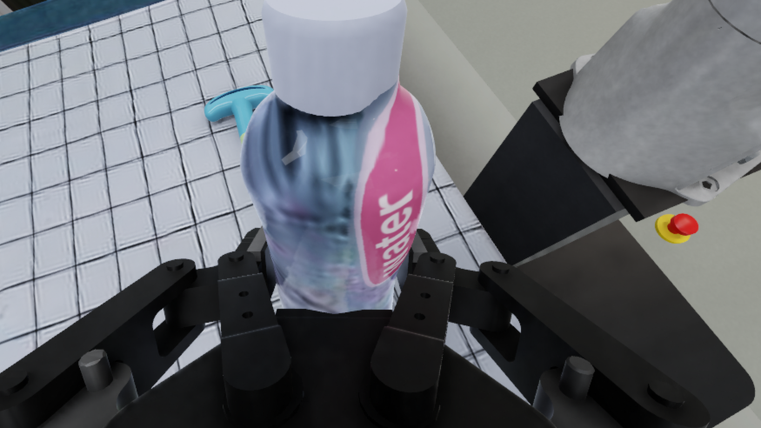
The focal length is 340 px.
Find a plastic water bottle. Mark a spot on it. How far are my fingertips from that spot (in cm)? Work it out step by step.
Where the fingertips would meet: at (337, 240), depth ≈ 15.6 cm
Plastic water bottle: at (363, 165), depth ≈ 7.9 cm
Forward = object depth − fingertip depth = 7.9 − 15.6 = -7.7 cm
Right of the fingertips ≈ 0.5 cm
Down from the fingertips ≈ -2.3 cm
Total distance = √(forward² + right² + down²) = √((-7.7)² + 0.5² + (-2.3)²) = 8.1 cm
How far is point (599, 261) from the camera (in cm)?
85.5
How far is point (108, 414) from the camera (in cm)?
6.9
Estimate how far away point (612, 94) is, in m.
0.299
